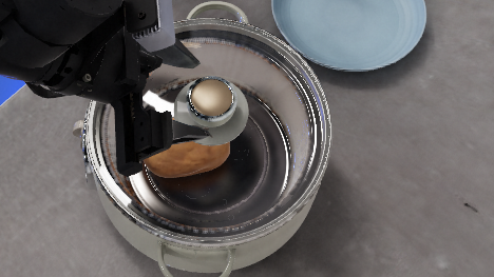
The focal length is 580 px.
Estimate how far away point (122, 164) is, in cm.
41.4
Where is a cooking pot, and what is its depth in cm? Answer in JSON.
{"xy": [164, 250], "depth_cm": 53.6}
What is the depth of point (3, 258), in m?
0.641
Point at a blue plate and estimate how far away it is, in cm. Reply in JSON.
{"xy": [357, 27], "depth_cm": 76.0}
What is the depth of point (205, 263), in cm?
55.9
